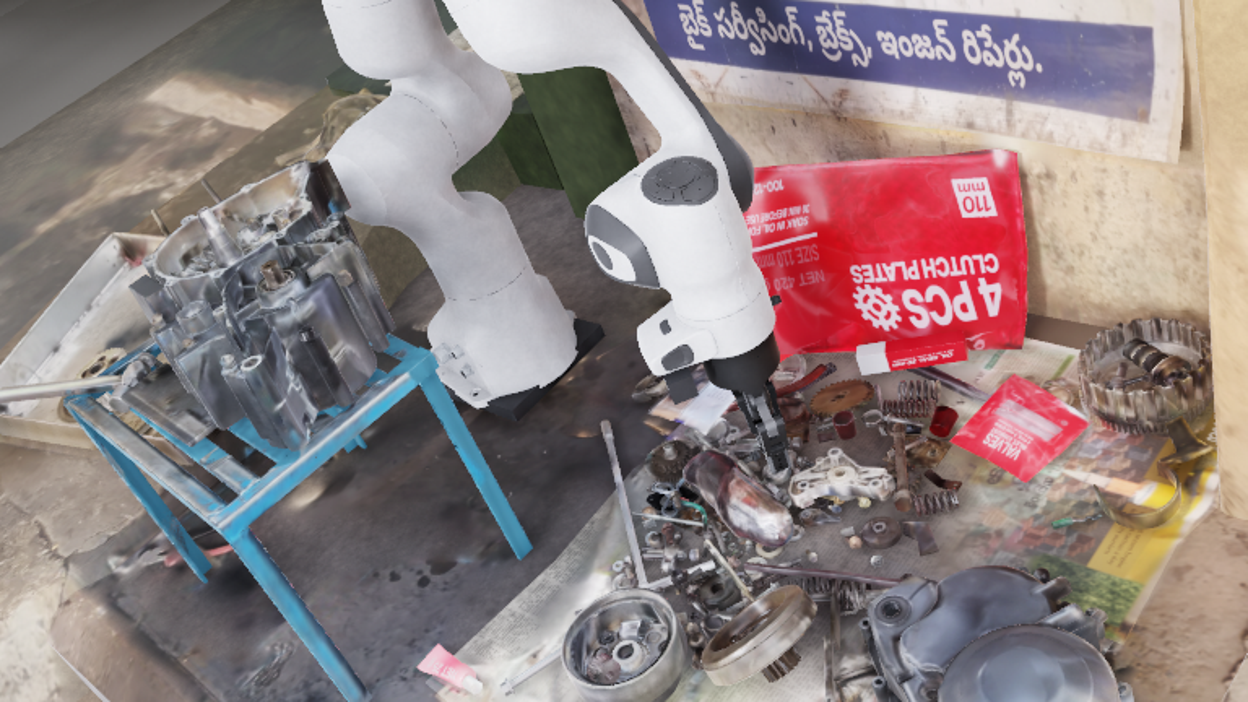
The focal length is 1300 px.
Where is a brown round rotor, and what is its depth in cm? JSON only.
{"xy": [769, 654], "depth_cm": 109.1}
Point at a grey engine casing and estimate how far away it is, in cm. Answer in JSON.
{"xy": [257, 288], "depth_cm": 116.7}
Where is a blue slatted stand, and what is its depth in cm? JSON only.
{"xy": [281, 476], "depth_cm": 115.7}
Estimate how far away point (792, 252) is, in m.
1.39
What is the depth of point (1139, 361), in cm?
127.2
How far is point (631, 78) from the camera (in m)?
1.23
